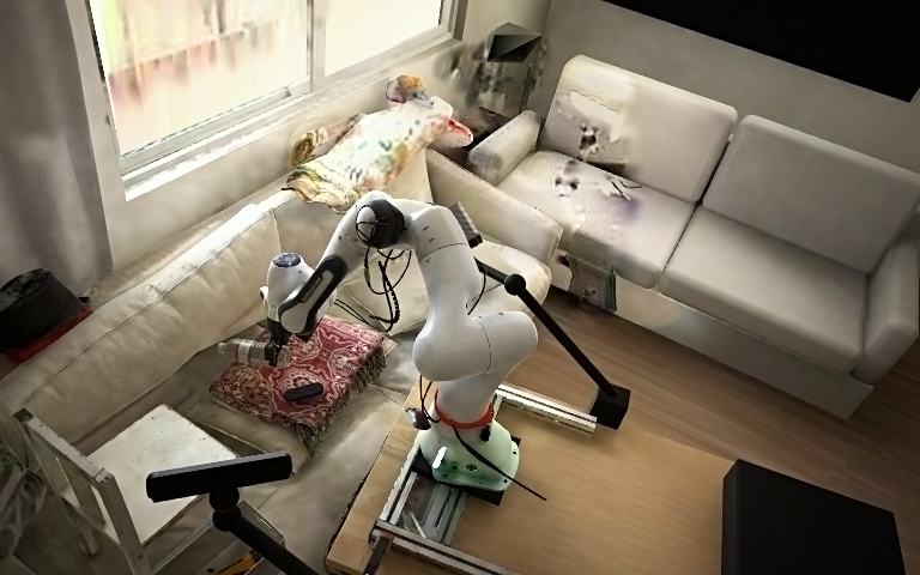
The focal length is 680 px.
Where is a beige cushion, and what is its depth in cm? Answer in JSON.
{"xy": [264, 439], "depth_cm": 187.4}
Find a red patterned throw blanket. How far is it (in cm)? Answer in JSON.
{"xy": [355, 353], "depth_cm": 205.5}
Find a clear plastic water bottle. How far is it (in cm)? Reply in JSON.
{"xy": [244, 351], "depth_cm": 187.7}
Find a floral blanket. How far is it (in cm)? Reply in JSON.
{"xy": [371, 158], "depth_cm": 241.9}
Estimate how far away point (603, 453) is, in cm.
165.1
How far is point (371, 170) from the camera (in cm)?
239.2
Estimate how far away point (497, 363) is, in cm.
128.7
